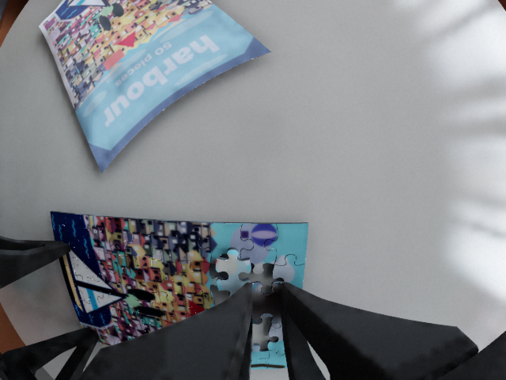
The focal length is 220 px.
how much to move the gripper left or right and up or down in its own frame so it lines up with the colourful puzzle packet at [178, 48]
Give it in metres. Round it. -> left 0.04 metres / up 0.11 metres
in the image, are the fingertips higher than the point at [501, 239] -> no
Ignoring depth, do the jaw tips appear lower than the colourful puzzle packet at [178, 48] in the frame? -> yes
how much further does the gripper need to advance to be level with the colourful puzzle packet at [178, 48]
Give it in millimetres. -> about 6 millimetres
